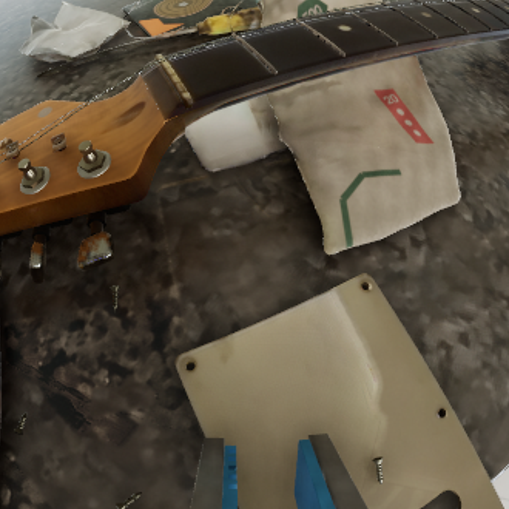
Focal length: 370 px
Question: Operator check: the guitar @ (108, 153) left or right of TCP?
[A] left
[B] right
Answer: A

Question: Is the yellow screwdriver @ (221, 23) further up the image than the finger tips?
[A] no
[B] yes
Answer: B

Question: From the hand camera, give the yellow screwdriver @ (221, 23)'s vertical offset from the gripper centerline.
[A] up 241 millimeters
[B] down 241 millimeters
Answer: A

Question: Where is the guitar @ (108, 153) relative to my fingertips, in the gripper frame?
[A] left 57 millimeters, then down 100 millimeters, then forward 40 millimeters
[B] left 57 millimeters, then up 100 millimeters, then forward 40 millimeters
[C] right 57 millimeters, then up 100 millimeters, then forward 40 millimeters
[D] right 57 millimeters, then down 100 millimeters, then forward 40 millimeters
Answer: B

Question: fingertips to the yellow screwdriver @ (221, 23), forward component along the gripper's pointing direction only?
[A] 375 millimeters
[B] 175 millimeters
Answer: B

